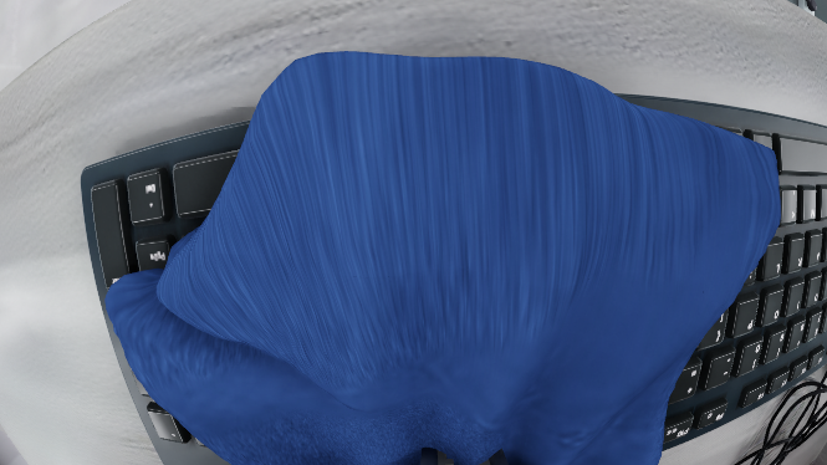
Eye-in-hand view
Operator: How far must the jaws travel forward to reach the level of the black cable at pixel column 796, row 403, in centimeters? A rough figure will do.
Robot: 3 centimeters.
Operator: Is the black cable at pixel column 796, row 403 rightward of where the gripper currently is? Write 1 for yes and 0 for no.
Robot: 1
